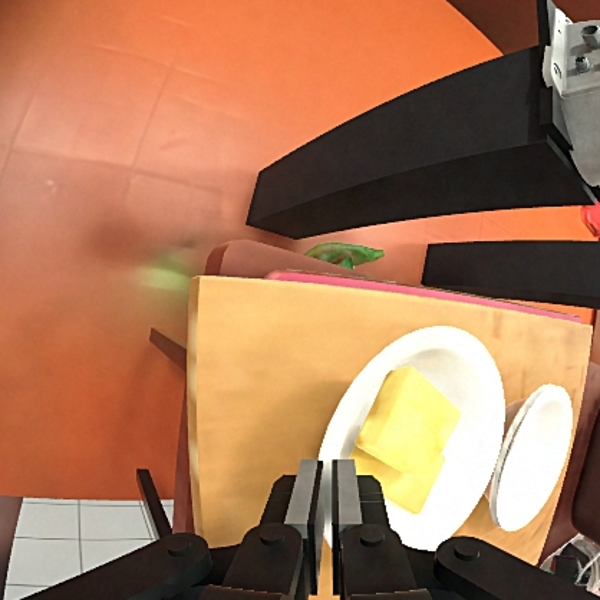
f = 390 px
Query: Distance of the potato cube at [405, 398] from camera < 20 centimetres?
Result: Yep
